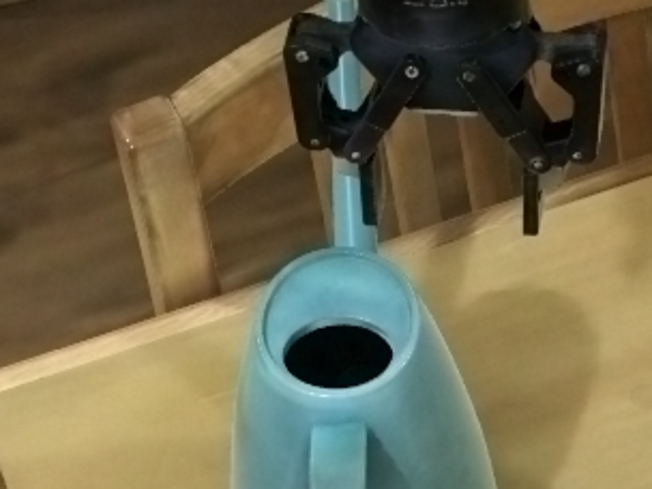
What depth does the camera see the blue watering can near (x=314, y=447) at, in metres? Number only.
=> 1.53
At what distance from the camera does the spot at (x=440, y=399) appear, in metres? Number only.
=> 1.57
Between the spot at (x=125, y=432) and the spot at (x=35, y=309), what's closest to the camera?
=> spot at (x=125, y=432)
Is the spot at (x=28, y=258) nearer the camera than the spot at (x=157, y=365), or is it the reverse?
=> spot at (x=157, y=365)
